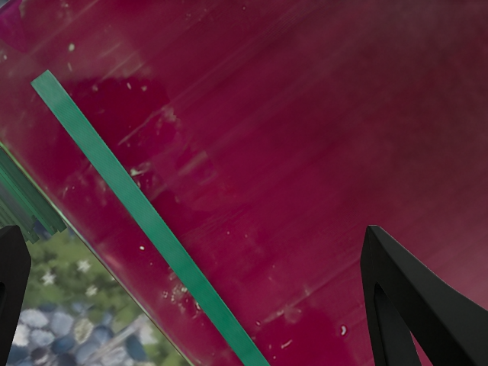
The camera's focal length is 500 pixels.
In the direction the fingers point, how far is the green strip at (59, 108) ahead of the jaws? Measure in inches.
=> 7.7 inches from the fingertips.
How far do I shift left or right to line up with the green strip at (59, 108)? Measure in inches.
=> 4.3 inches to the left or so.
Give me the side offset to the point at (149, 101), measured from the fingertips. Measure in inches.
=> About 1.9 inches to the left, I think.
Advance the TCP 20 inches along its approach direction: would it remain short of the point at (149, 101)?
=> No
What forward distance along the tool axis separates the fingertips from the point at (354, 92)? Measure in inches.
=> Roughly 8.1 inches.
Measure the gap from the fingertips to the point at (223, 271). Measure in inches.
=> 9.0 inches.
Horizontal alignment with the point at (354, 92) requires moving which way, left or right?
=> From what I can see, right.
